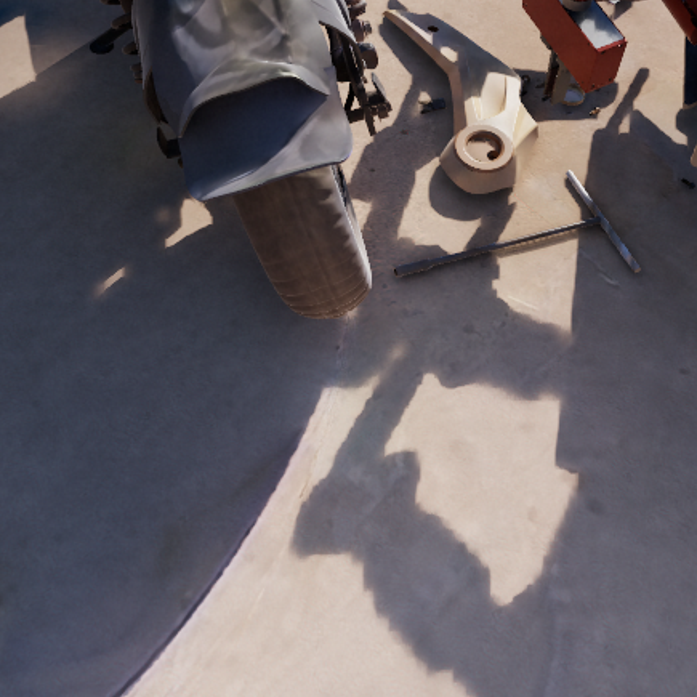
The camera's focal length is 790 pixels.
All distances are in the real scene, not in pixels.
> How far from the spot at <172, 470> is the spot at <657, 433>? Tell me briefly.
~52.7cm
> What's the camera depth reading for the beige side panel located at <511, 136>? Tell me briefly.
Maybe 106.8cm.
> Give the 3D distance separating the spot at <74, 628> and the beige side panel located at <511, 136>. Tell me briefly.
Around 77.2cm, point to point.
